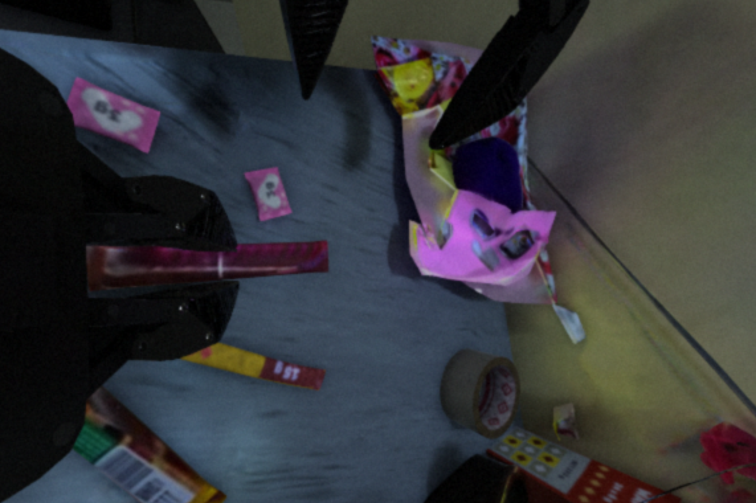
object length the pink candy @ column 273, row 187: 4 cm
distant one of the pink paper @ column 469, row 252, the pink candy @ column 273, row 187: the pink paper
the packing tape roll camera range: 35 cm
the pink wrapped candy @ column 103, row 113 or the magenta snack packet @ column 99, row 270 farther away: the pink wrapped candy
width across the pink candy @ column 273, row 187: 3 cm
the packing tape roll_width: 10 cm
